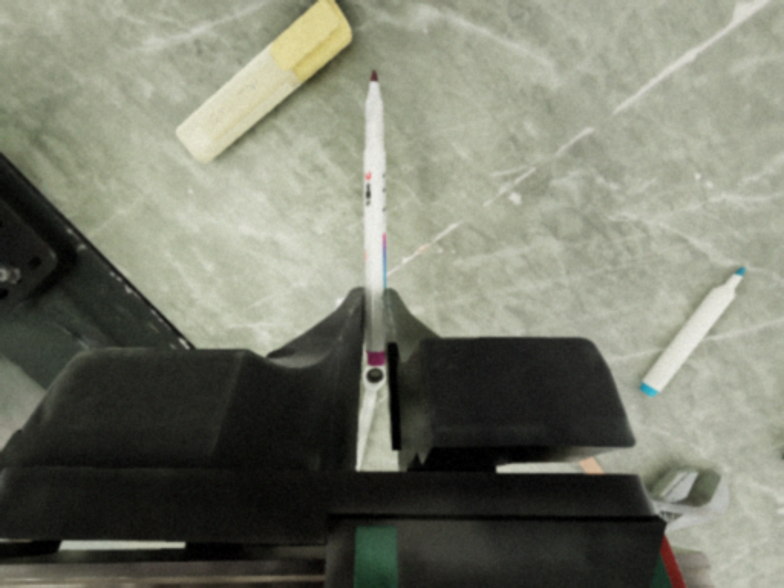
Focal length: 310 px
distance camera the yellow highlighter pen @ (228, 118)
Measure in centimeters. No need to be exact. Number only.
18
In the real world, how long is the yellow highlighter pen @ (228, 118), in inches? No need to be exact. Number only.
3
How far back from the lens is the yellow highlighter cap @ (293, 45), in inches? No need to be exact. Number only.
7
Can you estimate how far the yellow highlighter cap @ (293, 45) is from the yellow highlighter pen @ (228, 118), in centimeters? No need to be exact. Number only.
5
